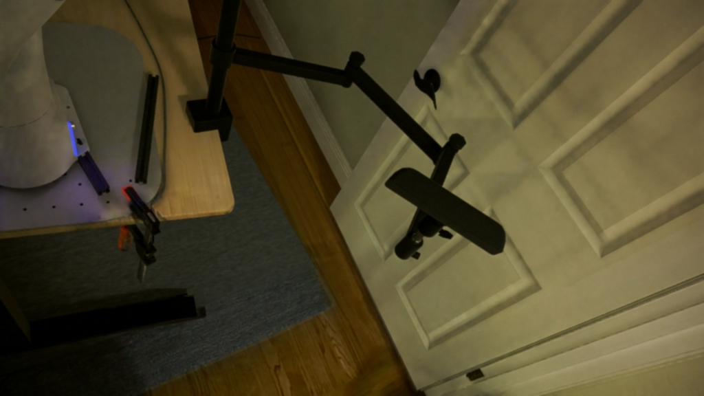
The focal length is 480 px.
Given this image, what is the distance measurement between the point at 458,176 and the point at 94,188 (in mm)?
920

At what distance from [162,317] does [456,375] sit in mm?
983

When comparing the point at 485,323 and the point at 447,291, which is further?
the point at 447,291

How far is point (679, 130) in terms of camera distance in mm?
849

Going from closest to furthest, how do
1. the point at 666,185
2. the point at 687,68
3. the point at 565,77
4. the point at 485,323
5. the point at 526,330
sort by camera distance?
the point at 687,68, the point at 666,185, the point at 565,77, the point at 526,330, the point at 485,323

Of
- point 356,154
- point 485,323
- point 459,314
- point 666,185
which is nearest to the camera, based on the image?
point 666,185

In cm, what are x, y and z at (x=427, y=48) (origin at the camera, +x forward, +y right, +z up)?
(152.4, 24.0, 47.7)

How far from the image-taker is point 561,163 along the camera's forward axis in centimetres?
107.0

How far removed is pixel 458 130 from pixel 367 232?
0.655 m

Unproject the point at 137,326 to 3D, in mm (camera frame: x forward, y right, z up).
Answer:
(1494, -670, -403)

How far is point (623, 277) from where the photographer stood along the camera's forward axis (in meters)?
0.997

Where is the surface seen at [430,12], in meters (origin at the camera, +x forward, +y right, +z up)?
(1.476, 0.243, 0.575)

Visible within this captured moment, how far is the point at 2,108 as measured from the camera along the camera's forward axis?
2.101 feet

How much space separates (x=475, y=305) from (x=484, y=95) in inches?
24.00

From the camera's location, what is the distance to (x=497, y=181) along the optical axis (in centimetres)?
122.9

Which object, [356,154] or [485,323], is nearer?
[485,323]

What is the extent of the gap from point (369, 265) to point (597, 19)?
1193 mm

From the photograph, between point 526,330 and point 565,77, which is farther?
point 526,330

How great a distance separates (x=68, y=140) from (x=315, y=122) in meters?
1.498

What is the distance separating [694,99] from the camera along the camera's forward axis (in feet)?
2.688

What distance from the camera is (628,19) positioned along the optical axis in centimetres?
88.1

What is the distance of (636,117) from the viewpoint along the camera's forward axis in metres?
0.906

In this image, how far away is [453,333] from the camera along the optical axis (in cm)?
152.6
